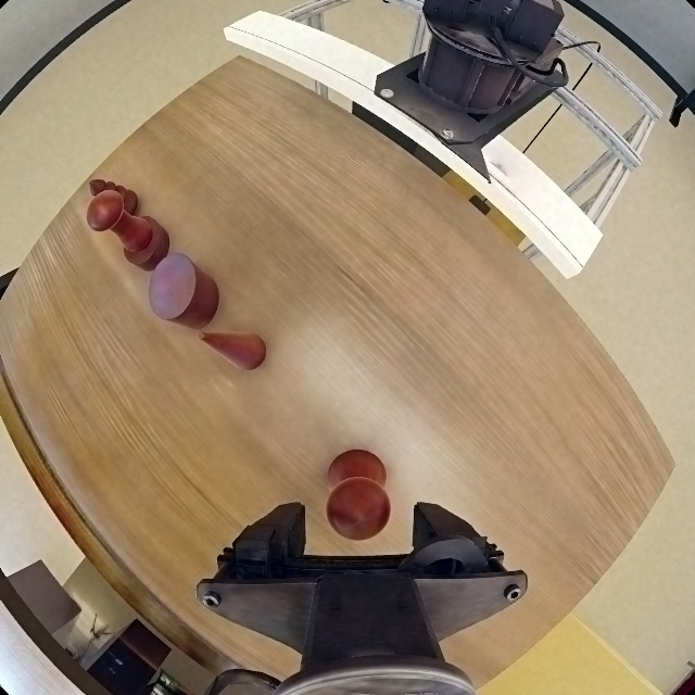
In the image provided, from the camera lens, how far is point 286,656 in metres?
0.189

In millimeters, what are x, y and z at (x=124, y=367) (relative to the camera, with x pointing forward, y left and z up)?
(214, 169, -15)

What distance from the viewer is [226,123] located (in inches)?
9.35

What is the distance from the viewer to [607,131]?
0.841 feet

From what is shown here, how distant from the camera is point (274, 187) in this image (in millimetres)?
229

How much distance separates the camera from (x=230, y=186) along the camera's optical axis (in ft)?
0.754

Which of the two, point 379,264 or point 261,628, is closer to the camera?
point 261,628

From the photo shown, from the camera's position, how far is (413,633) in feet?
0.170

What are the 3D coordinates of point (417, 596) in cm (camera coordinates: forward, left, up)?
(6.7, -1.8, -6.3)

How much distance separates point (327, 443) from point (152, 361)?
139mm

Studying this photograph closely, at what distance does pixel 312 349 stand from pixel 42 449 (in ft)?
0.886

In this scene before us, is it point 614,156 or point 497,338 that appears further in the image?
point 614,156

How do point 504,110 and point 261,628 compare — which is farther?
point 504,110

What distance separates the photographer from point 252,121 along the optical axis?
9.35 inches

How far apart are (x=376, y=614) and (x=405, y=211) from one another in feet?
0.771

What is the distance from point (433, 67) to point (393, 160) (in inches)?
4.22

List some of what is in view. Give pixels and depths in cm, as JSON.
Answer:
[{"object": "cone", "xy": [236, 345], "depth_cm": 17.3}, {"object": "cylinder", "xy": [185, 301], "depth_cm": 17.9}]

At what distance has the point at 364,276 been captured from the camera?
22.2cm
